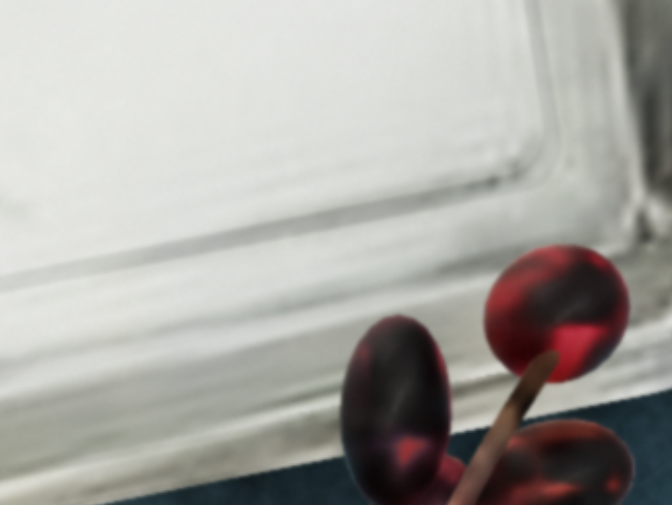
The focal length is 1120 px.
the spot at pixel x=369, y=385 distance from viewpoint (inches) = 5.4
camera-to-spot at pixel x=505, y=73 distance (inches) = 7.8
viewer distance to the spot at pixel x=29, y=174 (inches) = 7.7
